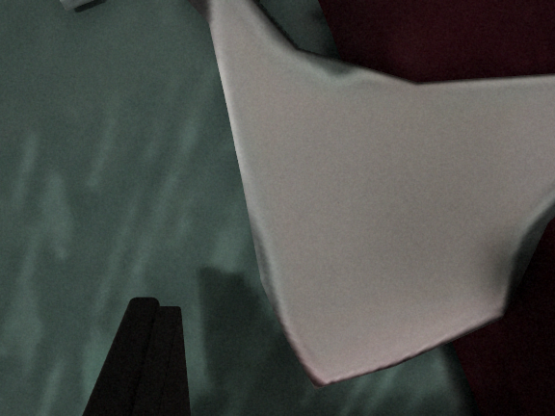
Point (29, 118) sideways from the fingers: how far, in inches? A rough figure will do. Left by 2in.
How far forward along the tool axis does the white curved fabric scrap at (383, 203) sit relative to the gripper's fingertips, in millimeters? 21mm.
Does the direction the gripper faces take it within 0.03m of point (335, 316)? Yes.
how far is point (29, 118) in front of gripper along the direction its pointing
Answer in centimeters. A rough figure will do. 2cm.
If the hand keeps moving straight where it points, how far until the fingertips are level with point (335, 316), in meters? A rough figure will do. 0.02m.
